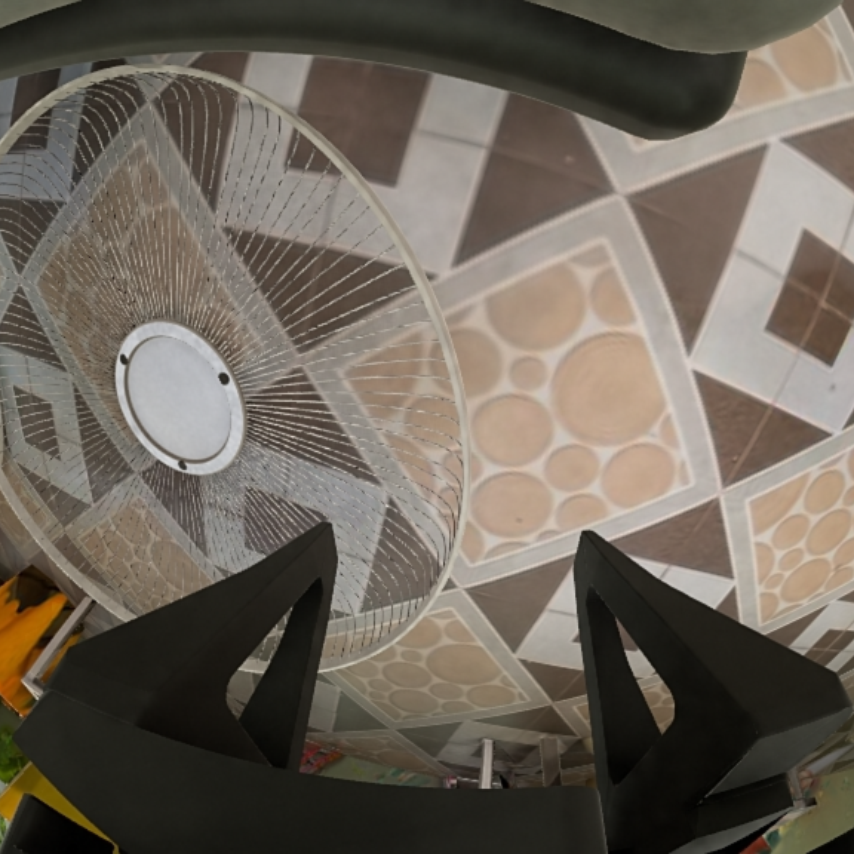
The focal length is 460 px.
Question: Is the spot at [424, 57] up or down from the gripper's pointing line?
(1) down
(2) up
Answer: 2

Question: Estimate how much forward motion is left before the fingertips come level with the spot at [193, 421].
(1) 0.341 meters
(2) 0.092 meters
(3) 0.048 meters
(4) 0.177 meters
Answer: 4

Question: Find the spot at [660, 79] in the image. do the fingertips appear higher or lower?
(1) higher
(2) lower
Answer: 2

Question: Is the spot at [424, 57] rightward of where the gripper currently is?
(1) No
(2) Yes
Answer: 1

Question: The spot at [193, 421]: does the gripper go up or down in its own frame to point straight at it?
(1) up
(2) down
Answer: 2

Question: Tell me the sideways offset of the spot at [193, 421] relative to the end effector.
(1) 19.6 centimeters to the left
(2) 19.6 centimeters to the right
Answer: 1

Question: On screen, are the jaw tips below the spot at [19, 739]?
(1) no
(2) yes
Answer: 1

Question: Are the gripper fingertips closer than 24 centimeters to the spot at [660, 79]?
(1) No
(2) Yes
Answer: 2

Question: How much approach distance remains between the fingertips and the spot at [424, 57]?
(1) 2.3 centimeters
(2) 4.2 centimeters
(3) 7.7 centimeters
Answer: 3

